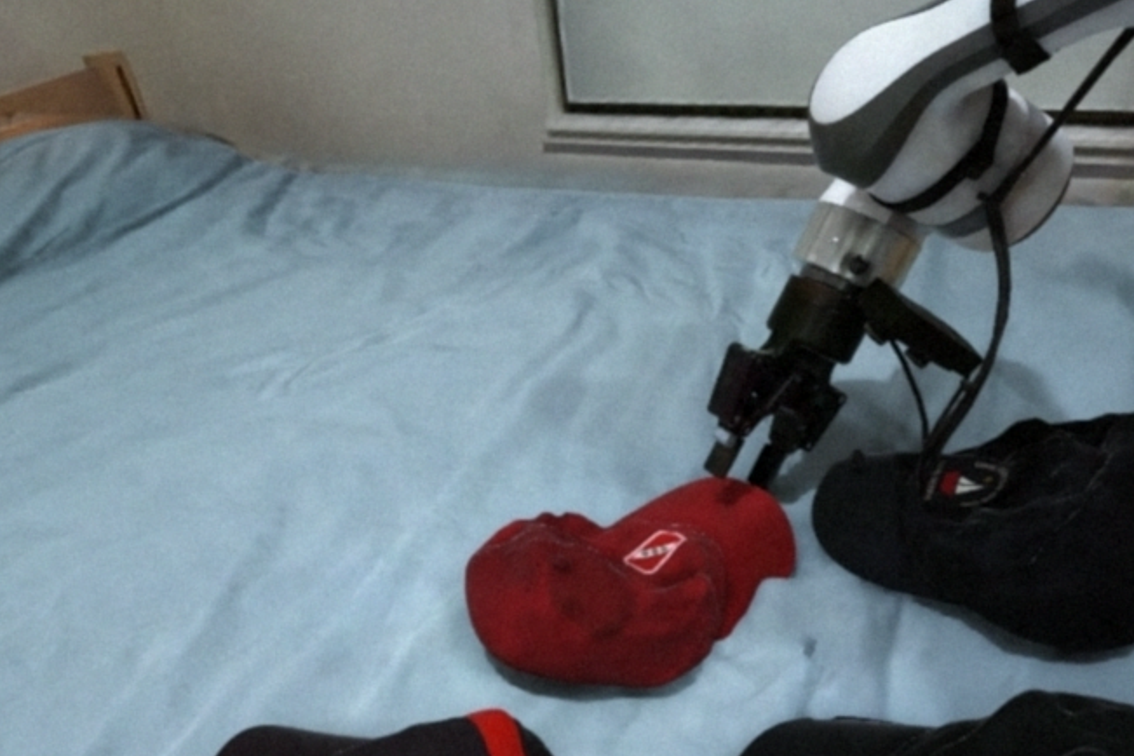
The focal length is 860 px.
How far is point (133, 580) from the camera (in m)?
0.756
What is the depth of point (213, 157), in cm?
159.9
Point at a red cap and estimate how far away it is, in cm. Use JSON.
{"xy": [655, 582], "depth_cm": 62.6}
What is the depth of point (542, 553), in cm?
61.7
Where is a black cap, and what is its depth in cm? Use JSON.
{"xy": [1120, 506], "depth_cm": 53.8}
